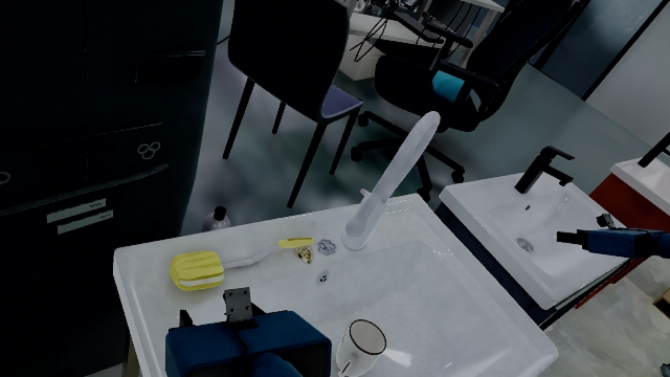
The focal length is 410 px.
- Does the white cup at [371, 341] or the yellow bottle brush at [193, 268] sit farther from the camera?
- The white cup
- How far from the camera would you say the surface at [260, 29] is? A rough figure will do.
- 121 centimeters
- Compute the norm of the vector from the white cup at [371, 341] to the yellow bottle brush at [193, 268]. A rough figure will do.
- 39 centimeters
- Which of these is closer to the viewer: the surface at [65, 94] or the surface at [187, 367]?
- The surface at [187, 367]
- Please tell me the depth of the surface at [483, 370] as seen from the camera. A rough figure will do.
- 75 centimeters
- I want to know how far the surface at [182, 231] is from the camera. A rough figure will do.
- 131 centimeters
- Depth estimate for the surface at [9, 93], please. A rough figure will do.
- 52 centimeters
- What distance is the surface at [154, 214] from the camera at? A rough figure will do.
- 89 centimeters
